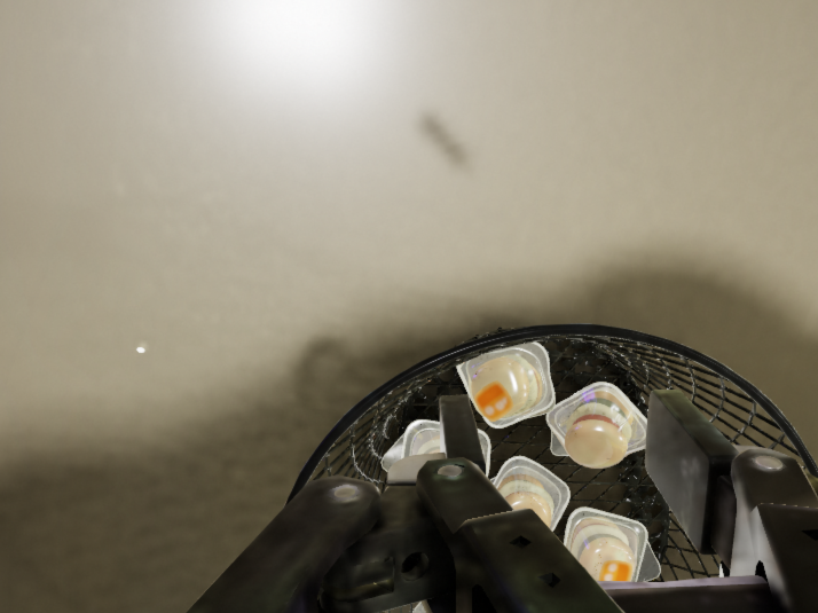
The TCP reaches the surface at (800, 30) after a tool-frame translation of 11.9 cm right, 10.8 cm up and 13.5 cm forward.
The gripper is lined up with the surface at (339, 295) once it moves 6.6 cm left and 0.3 cm up.
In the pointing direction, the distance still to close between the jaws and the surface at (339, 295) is 13.1 cm.
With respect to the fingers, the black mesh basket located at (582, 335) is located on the right.
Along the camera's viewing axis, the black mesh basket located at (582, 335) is 19.0 cm out.
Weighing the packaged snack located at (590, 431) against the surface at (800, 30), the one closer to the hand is the packaged snack located at (590, 431).
